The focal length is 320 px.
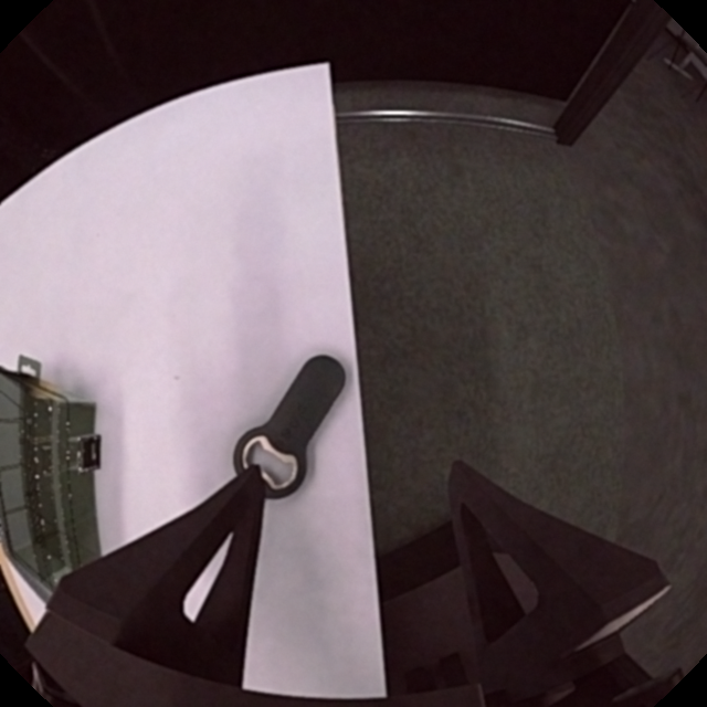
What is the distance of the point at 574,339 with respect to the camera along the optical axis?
80.7 centimetres

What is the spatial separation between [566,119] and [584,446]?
114.7cm

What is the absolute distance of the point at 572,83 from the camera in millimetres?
705

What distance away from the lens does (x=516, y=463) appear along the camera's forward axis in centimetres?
78.1

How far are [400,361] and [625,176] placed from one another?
130.1cm

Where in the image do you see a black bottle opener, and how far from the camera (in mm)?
(294,419), 174 mm

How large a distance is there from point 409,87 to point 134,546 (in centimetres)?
137.8

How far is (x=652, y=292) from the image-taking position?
31.95 inches

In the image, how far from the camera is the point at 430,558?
2.019 feet

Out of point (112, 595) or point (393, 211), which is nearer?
point (112, 595)

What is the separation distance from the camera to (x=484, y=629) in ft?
0.203

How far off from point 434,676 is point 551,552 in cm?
92.1

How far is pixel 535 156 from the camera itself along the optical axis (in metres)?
0.867

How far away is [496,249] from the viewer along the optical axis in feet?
2.746

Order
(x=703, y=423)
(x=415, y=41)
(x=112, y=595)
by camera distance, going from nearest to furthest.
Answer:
(x=112, y=595)
(x=415, y=41)
(x=703, y=423)

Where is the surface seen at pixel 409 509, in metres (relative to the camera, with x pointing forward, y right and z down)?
(0.780, 0.150, 0.420)

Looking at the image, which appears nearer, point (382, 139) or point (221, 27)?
point (221, 27)

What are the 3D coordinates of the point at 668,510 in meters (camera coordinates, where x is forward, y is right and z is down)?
(0.729, 1.293, 0.645)
